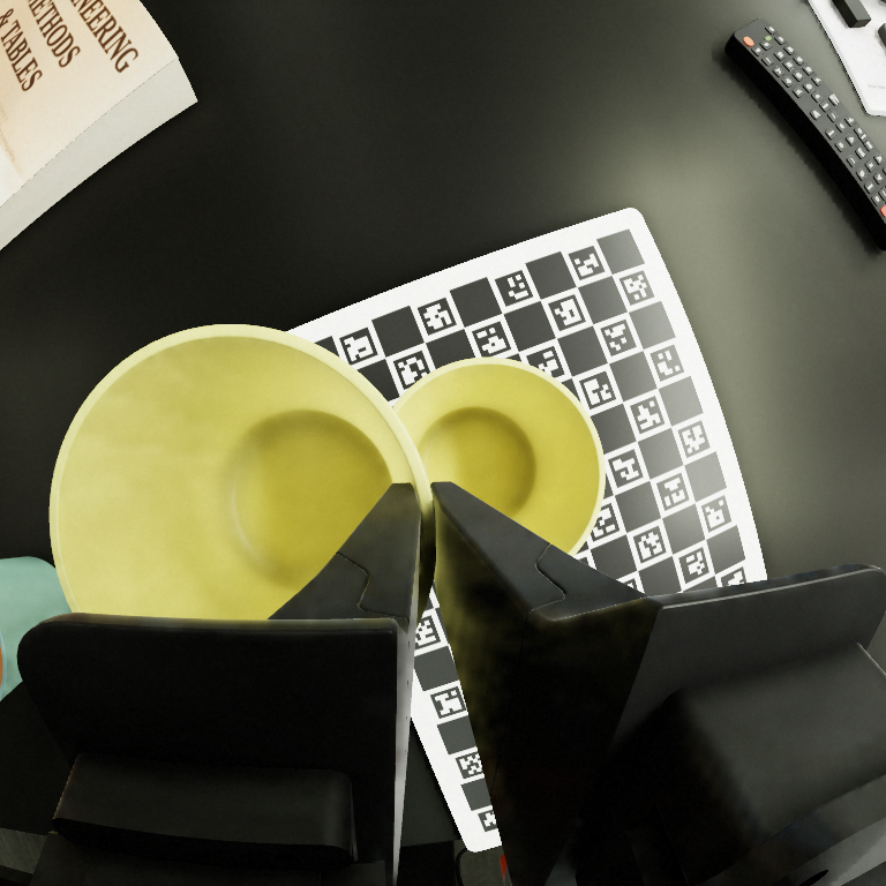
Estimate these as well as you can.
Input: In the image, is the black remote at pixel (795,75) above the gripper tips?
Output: Yes.
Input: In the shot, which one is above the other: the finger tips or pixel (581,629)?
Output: The finger tips.
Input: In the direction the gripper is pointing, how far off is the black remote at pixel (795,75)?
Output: Approximately 19.8 centimetres.
